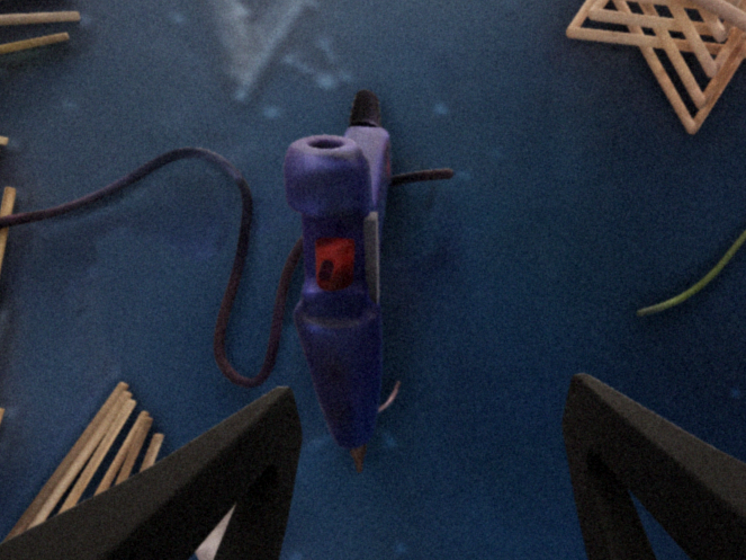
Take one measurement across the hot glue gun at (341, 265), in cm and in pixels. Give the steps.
Real size ≈ 10.5 cm
Opposite edges: (336, 136), (350, 453)
Size in pixels = √((350 - 336)² + (453 - 136)²) = 317 px
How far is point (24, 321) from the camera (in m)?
0.195
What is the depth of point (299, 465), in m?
0.191
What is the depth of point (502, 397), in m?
0.198
